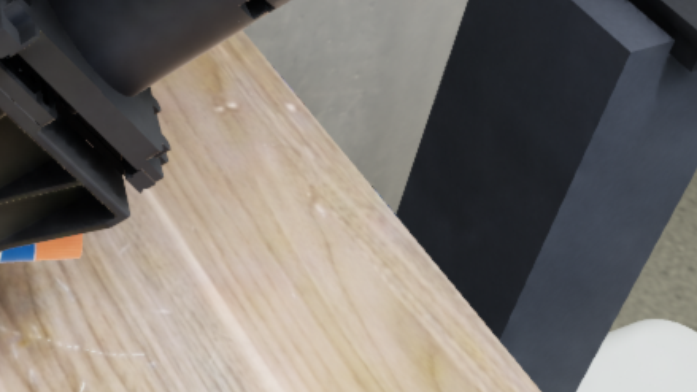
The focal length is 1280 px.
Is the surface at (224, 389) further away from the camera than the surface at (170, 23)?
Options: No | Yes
Yes
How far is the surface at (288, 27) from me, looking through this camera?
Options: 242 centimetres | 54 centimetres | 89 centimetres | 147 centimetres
147 centimetres
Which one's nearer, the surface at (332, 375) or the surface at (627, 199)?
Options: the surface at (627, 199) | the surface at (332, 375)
the surface at (332, 375)
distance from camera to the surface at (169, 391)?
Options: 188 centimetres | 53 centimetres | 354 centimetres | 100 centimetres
53 centimetres
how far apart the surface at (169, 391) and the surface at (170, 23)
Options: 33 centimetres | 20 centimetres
20 centimetres
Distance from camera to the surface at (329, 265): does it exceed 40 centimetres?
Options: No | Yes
Yes
